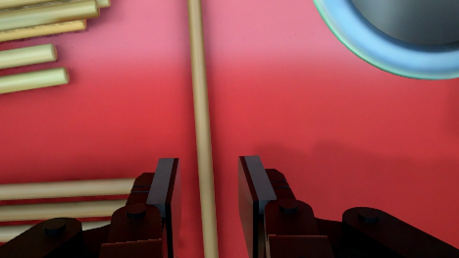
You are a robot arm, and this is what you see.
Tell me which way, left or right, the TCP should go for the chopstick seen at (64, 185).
Left
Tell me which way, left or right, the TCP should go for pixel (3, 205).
Left
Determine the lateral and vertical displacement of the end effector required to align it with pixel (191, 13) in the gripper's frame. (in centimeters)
Left by 0.6cm / up by 5.5cm
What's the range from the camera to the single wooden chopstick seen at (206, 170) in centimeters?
About 20.8cm
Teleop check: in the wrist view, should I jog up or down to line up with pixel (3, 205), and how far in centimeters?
Down by 3.1cm
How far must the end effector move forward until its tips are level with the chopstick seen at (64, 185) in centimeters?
About 5.3cm
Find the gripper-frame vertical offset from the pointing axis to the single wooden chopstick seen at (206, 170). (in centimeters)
Down by 1.4cm
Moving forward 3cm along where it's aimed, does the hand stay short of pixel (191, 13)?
Yes
